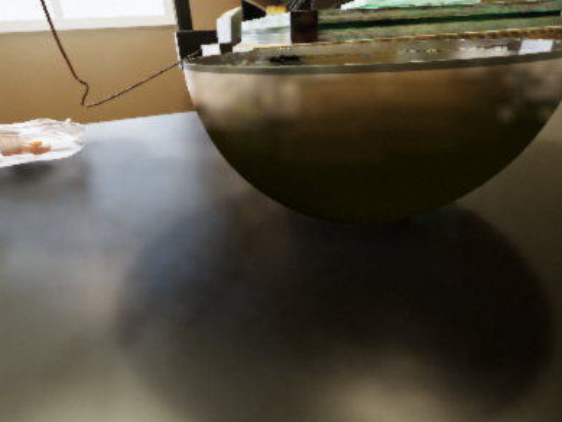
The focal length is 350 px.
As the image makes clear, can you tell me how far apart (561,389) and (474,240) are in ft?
0.190

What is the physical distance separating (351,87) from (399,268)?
6.0 centimetres

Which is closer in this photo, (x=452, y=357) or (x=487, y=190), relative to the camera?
(x=452, y=357)

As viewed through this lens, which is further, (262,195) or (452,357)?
(262,195)

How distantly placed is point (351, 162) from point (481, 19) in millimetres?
611

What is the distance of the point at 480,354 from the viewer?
0.261 ft

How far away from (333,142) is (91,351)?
77mm

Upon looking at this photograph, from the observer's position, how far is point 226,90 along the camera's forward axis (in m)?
0.089

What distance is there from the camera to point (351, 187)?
9.2 cm

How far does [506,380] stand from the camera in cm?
7.3

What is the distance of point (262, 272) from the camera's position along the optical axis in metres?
0.111

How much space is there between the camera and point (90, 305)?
0.327 ft

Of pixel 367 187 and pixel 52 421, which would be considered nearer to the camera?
pixel 52 421

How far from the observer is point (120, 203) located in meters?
0.164

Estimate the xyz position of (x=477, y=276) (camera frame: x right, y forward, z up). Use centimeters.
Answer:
(5.8, 10.5, -2.0)

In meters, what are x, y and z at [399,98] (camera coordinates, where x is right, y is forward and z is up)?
(0.024, 0.074, 0.023)

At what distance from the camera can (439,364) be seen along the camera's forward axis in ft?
0.254
